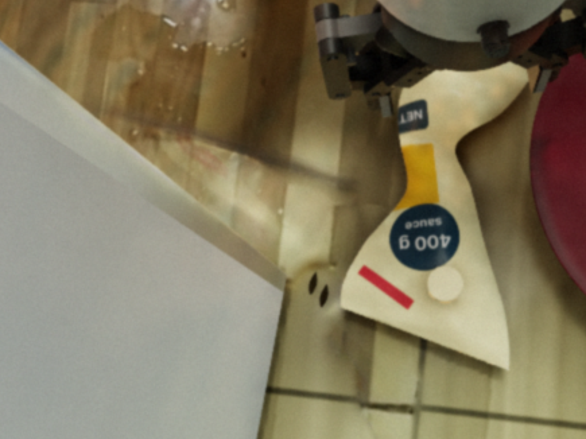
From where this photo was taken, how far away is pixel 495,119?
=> 0.647 m
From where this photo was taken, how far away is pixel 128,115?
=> 0.695 m
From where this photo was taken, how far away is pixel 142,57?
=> 0.703 m
